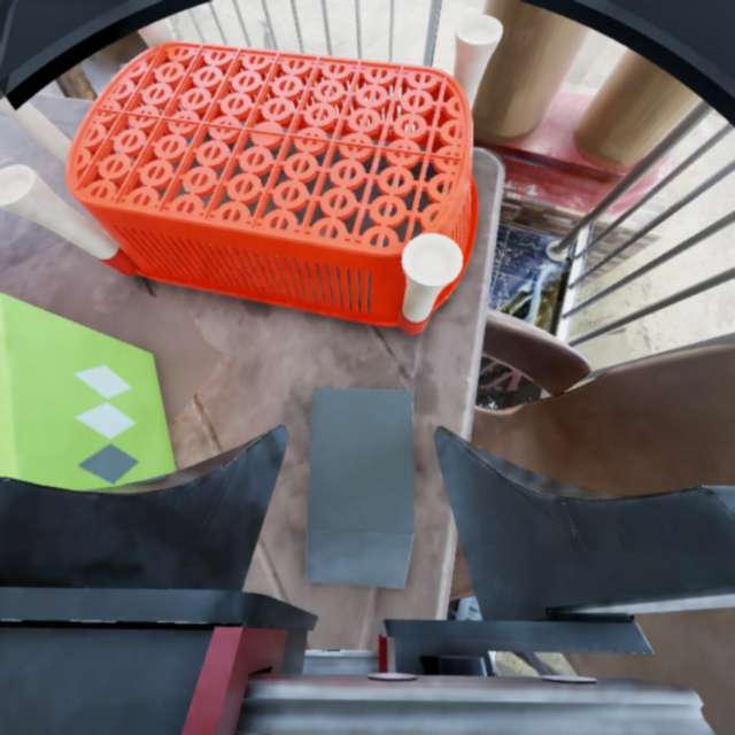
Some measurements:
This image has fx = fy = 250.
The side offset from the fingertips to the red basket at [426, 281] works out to 0.034m to the right.
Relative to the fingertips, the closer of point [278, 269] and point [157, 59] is point [278, 269].
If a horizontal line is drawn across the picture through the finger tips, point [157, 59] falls above it.
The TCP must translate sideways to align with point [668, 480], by 0.327m to the right.
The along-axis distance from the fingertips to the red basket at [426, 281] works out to 0.042m.
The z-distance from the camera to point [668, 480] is 0.268m.
